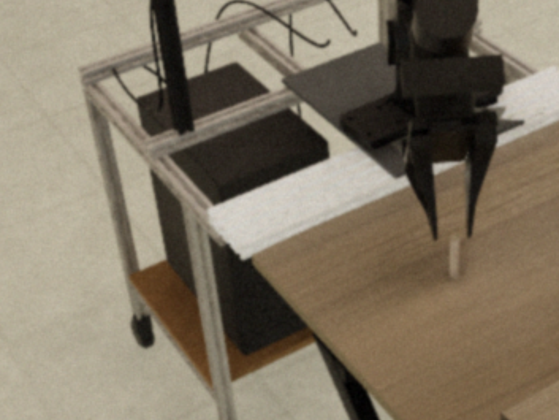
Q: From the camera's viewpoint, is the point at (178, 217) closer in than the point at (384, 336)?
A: No
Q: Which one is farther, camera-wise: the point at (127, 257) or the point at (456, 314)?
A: The point at (127, 257)
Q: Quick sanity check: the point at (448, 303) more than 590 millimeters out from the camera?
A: Yes
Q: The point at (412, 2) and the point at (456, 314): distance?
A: 301 millimeters
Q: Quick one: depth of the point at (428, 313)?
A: 1103 millimeters
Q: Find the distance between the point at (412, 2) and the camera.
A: 1085 millimeters
